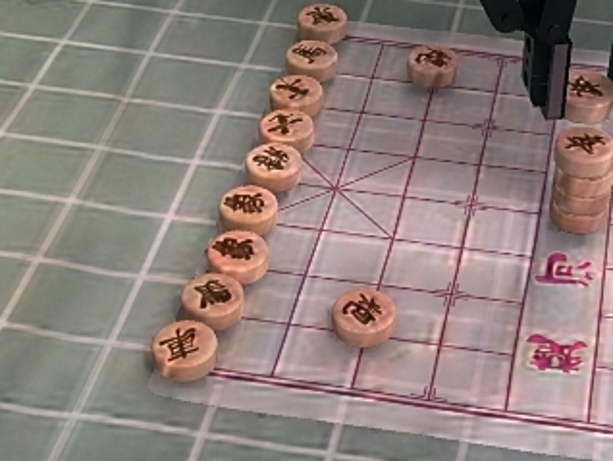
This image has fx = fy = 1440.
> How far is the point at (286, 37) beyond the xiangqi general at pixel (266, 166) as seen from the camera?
Roughly 101 mm farther from the camera.
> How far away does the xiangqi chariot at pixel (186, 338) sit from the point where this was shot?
Its depth is about 555 mm.
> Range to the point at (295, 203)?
Roughly 633 mm.
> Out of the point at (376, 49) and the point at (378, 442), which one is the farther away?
The more distant is the point at (376, 49).
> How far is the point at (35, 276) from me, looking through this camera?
I'd say 601 mm.
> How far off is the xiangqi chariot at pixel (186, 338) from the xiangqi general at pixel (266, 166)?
Estimated: 109 mm.
